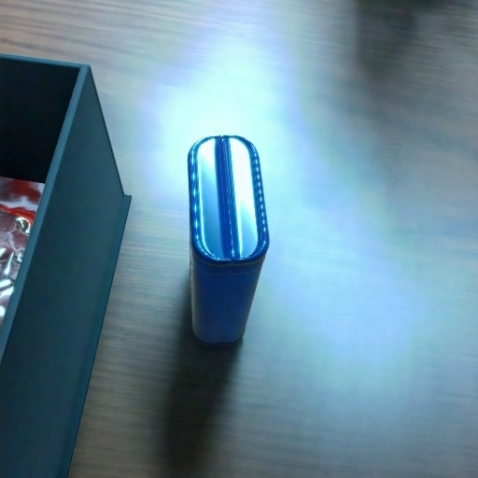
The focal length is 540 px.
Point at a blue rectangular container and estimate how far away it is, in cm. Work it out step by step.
Position in the image: (218, 201)
Edges: (189, 240), (269, 239)
Size in pixels = √((269 − 189)² + (240 − 239)²) = 80 px
Actual size ≈ 2.2 cm
Distance = focal length × actual size / size in pixels = 540 × 2.2 / 80 = 14.8 cm
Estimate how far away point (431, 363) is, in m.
0.215
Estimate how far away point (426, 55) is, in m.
0.296
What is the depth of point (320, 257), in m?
0.234
